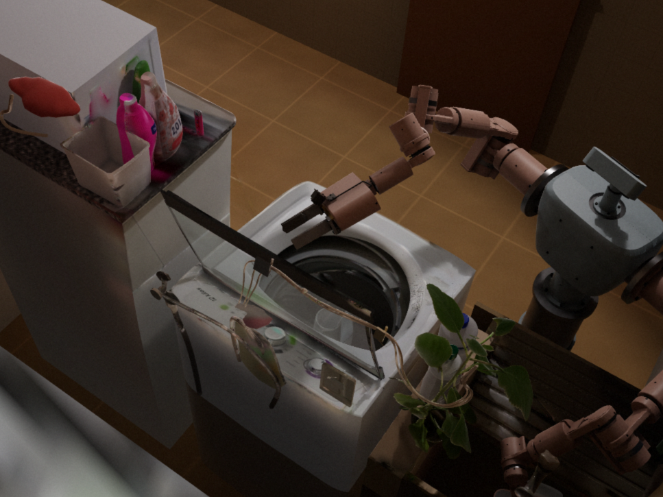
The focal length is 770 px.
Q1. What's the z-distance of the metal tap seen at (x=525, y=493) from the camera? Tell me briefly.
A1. 1.52 m from the camera.

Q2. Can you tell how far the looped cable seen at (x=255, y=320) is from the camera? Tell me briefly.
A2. Somewhere near 1.73 m.

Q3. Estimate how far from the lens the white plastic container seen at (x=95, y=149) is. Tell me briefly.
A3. The camera is 1.91 m from the white plastic container seen at (x=95, y=149).

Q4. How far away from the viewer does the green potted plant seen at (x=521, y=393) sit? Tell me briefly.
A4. Depth: 1.56 m.

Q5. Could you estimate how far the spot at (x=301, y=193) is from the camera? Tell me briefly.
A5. The spot at (x=301, y=193) sits about 2.43 m away.

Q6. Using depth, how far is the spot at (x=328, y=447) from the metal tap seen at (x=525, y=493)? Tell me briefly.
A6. roughly 0.66 m

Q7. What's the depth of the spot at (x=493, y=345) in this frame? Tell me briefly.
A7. The depth is 2.10 m.

